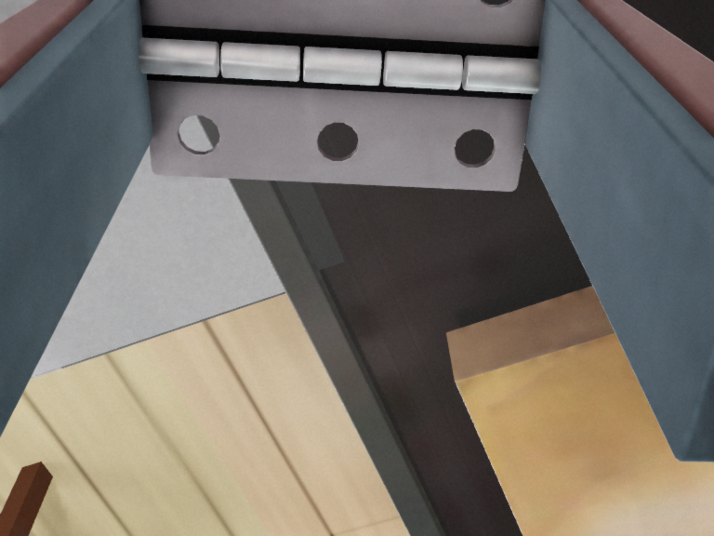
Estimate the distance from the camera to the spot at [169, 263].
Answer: 67.8 cm.
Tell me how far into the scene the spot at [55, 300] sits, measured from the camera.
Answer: About 7.1 cm.
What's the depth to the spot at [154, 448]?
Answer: It's about 130.9 cm away.
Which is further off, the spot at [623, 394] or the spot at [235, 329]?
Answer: It would be the spot at [235, 329].
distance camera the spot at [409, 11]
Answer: Somewhere near 10.1 cm.
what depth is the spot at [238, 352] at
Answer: Its depth is about 121.5 cm.
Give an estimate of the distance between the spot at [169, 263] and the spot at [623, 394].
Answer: About 54.6 cm.
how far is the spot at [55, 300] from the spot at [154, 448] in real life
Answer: Approximately 130.1 cm.
